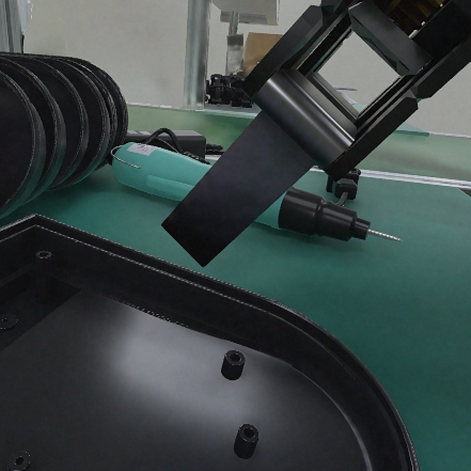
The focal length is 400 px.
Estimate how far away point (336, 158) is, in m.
0.100
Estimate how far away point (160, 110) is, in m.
1.025
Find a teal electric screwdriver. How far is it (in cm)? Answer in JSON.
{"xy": [163, 165], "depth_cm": 34.0}
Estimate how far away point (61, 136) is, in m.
0.293
